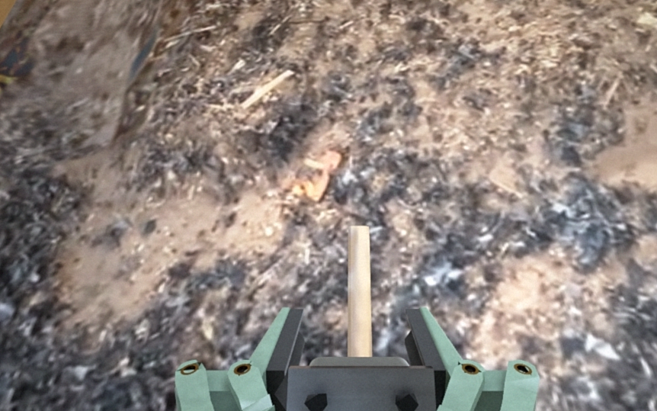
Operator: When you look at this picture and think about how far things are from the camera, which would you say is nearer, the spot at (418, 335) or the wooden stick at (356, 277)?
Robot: the spot at (418, 335)
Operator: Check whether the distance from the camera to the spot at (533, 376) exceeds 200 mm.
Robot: no
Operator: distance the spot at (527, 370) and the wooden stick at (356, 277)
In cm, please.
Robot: 11.2 cm
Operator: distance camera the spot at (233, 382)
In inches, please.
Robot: 4.4 in
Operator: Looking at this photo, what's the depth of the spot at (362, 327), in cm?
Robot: 19.4 cm
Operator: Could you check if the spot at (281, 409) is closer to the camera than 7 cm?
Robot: no
